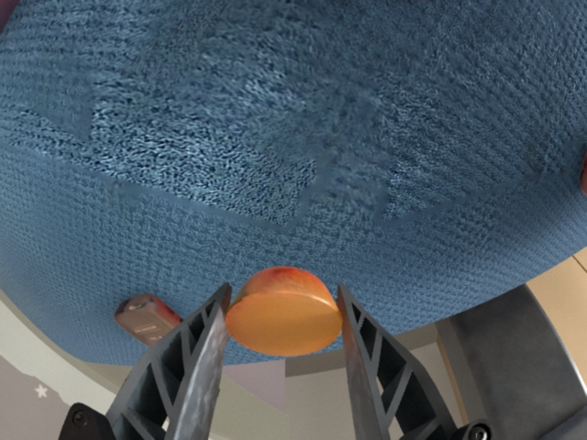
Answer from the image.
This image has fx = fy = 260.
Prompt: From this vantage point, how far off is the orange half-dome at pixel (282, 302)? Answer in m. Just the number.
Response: 0.074

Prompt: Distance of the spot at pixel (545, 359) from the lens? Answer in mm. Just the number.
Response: 151

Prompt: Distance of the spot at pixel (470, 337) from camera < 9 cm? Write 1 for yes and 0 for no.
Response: 0

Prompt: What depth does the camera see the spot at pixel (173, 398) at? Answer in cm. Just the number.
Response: 4.9

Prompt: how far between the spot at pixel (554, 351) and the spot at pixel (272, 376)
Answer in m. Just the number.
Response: 1.235

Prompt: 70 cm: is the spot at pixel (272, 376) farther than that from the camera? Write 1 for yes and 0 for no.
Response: 1

